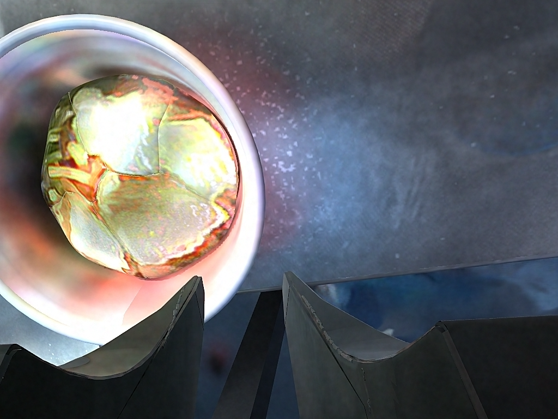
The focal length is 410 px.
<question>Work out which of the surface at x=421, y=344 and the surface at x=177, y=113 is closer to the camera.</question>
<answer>The surface at x=421, y=344.</answer>
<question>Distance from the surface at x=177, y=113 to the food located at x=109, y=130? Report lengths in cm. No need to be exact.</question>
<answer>4 cm.</answer>
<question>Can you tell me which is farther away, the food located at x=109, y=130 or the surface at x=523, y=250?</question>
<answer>The surface at x=523, y=250.</answer>
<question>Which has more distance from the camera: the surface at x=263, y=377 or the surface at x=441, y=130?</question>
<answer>The surface at x=263, y=377.</answer>
